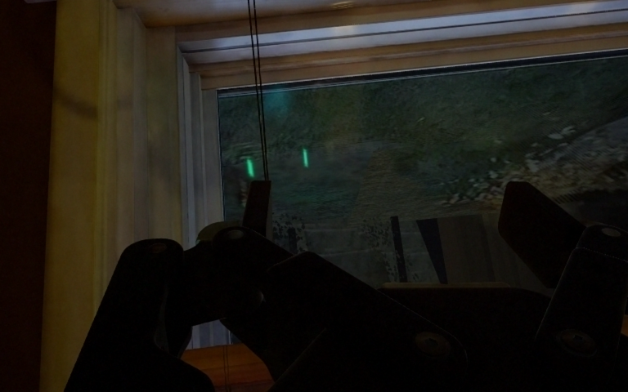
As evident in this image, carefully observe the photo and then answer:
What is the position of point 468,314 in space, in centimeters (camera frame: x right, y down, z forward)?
(3.2, 2.4, 9.0)

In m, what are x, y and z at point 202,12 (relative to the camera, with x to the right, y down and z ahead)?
(-0.113, -0.185, 0.444)

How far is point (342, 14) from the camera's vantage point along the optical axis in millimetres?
460

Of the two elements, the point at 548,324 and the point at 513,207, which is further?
the point at 513,207

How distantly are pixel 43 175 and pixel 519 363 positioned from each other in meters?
0.39

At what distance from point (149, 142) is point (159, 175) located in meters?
0.04

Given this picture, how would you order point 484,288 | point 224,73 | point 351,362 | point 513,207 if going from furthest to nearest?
point 224,73
point 513,207
point 484,288
point 351,362

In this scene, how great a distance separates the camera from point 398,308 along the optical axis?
0.08 m

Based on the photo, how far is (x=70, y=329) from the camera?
32.0 centimetres

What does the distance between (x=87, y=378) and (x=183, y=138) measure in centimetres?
40.0

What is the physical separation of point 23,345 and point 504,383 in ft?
1.22

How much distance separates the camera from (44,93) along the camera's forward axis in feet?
1.26

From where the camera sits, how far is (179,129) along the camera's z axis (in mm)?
436

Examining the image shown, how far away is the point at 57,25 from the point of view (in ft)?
1.26

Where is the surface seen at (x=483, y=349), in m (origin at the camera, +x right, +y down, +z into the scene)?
(0.031, 0.028, 0.080)

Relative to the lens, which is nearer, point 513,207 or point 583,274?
point 583,274

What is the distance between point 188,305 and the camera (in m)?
0.11

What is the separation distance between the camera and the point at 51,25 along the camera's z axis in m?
0.40

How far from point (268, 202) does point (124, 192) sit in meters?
0.29

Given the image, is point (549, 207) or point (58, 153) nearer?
point (549, 207)

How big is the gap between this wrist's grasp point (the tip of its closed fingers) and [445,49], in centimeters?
39.1

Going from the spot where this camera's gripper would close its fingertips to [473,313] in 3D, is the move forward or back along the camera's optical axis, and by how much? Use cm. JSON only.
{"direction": "back", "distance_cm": 8.2}

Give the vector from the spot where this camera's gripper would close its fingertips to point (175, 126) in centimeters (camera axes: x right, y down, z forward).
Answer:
(-16.3, -6.7, 26.1)

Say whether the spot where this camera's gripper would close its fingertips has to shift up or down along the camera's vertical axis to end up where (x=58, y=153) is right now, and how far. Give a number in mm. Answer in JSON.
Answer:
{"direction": "up", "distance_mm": 32}

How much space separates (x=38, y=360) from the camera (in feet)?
1.09

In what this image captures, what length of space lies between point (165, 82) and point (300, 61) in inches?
5.90

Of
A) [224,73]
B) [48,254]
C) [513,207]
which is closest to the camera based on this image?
[513,207]
